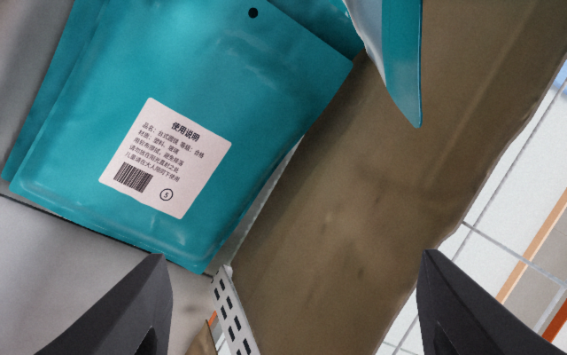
Q: Say the depth of the teal packet at column 401, row 46. I need it in centimetres.
A: It's roughly 13.1 cm from the lens.
Q: depth from camera for the spot at pixel column 326, row 299
I need it in centimetres.
A: The spot at pixel column 326, row 299 sits about 34.1 cm away.
Q: How long would a straight line from the spot at pixel column 25, row 96 to the spot at pixel column 148, row 319 be (centimetres)?
A: My estimate is 38.1 cm.
